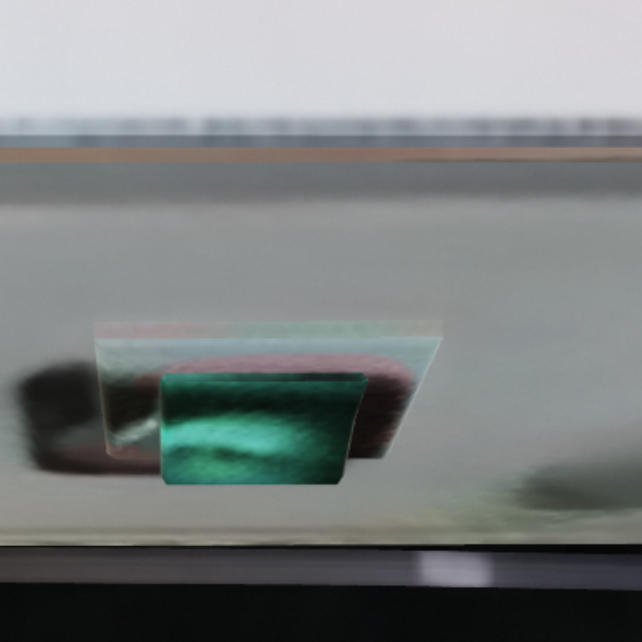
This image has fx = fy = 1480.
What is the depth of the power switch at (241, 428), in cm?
13.9
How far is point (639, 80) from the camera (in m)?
0.092
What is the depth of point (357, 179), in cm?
10.0
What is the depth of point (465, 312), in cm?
12.2
